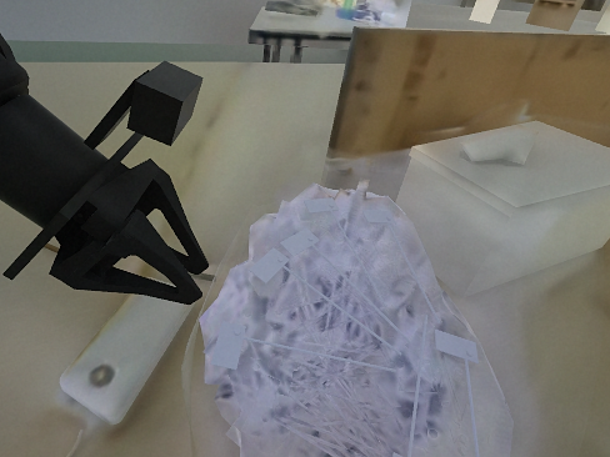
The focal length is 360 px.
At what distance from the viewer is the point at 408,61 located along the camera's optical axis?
506 millimetres

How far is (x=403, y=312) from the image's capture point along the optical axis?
0.347 meters

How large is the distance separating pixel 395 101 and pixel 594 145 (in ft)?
1.129

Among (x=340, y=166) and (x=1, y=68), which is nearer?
(x=1, y=68)

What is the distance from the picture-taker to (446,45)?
0.524 meters

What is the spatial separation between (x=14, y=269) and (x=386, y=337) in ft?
0.915

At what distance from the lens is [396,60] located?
49.4 cm

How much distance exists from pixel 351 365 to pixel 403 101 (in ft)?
1.296

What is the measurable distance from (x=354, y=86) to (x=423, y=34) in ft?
0.372

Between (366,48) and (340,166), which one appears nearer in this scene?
(366,48)

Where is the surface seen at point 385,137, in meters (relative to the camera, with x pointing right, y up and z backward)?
(0.122, 0.140, -0.571)

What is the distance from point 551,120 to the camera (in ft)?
2.584

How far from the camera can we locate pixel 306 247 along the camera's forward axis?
1.192 ft

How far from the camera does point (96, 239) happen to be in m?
0.189

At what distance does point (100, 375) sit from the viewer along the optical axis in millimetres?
311

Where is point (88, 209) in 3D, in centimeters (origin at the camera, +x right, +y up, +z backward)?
(-11.6, 1.0, -18.2)

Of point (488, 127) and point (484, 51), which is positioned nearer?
point (484, 51)
